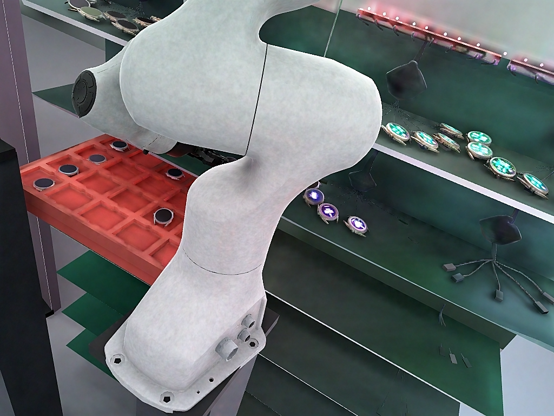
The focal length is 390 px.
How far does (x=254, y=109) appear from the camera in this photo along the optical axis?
34.4cm

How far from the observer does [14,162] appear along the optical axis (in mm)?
812

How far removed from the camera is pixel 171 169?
1163 millimetres

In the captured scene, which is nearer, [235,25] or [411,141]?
[235,25]

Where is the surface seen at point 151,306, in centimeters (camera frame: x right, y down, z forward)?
(-15.2, 11.9, 47.6)

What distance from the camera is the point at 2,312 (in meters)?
0.972

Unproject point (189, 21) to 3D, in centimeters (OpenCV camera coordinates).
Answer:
(-7.4, -15.6, 33.1)

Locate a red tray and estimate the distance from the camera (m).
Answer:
(150, 279), 0.894 m

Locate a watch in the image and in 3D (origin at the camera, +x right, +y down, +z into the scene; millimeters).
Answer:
(481, 150), at (372, -104, 717)

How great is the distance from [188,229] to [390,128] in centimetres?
41.8

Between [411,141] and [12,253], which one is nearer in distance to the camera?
[411,141]

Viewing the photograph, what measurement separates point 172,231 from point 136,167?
29.8 centimetres

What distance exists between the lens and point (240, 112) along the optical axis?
0.345 m

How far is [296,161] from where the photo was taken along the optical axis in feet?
1.226

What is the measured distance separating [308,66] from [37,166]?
946mm

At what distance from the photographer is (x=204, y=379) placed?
1.617 ft

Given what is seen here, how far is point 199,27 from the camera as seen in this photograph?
0.327 metres

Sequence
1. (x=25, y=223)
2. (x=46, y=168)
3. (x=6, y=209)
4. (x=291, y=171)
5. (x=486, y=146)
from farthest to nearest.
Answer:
(x=46, y=168), (x=25, y=223), (x=6, y=209), (x=486, y=146), (x=291, y=171)

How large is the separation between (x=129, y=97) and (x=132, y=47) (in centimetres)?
4.2
